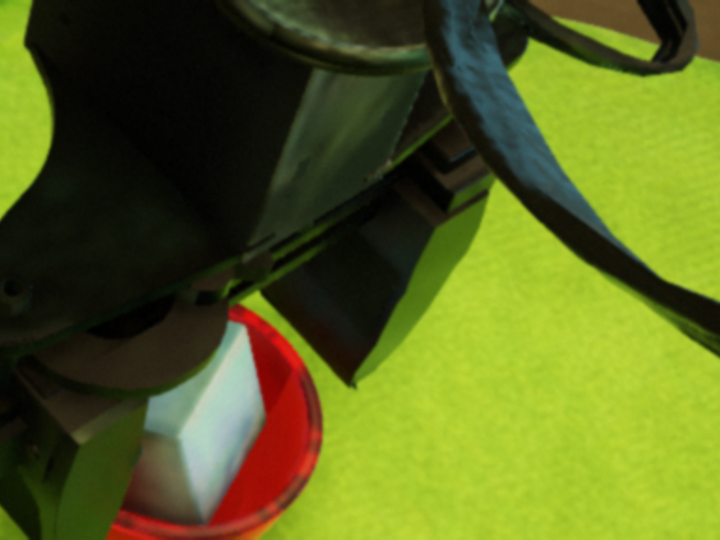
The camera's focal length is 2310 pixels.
camera to the spot at pixel (694,34) distance pls
A. 0.459 metres
B. 0.732 metres
C. 0.288 metres
D. 0.181 metres
Answer:
C
camera to the spot at pixel (419,14) distance pls
A. 0.175 metres
B. 0.269 metres
Answer:
B
camera to the spot at pixel (362,158) distance pls
A. 0.304 metres
B. 0.181 metres
Answer:
A
camera to the spot at pixel (578,473) distance pls
A. 0.689 metres
B. 0.238 metres
C. 0.405 metres
Answer:
C
camera to the spot at pixel (507,394) distance pls
A. 0.653 metres
B. 0.411 metres
Answer:
B
